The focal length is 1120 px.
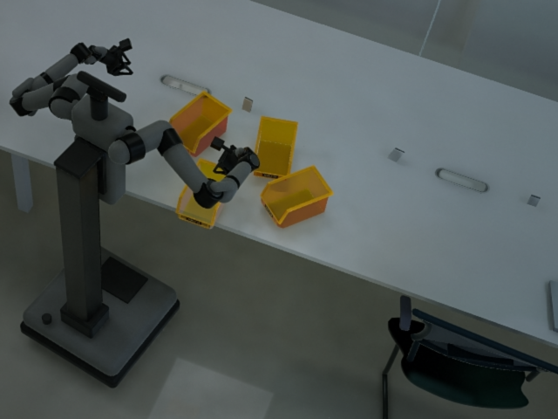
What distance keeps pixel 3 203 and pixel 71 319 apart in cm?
88.8

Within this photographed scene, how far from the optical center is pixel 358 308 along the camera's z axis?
196.29 inches

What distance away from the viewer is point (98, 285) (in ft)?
14.361

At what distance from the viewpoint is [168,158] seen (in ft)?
12.414

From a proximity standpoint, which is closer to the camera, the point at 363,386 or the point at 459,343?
the point at 459,343

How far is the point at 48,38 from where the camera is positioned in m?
4.716

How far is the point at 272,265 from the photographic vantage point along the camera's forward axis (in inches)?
199.71

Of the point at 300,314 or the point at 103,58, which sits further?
the point at 300,314

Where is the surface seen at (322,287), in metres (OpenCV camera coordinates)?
(0.193, 0.349, 5.031)

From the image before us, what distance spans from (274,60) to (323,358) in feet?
4.224

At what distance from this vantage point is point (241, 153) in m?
4.074

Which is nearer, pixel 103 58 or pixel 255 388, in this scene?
pixel 103 58

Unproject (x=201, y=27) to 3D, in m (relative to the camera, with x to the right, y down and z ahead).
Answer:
(-0.333, -0.785, 4.853)

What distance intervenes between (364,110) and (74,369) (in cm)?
161.3

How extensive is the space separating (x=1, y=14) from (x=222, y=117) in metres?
1.133

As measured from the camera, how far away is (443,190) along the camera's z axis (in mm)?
4455

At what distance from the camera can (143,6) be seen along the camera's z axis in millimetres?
4891

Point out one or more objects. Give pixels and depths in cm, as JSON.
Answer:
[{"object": "cable port", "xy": [196, 90], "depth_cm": 463.1}, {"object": "yellow-orange bin", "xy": [296, 190], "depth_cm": 435.9}, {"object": "mesh chair", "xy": [443, 352], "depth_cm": 418.6}]
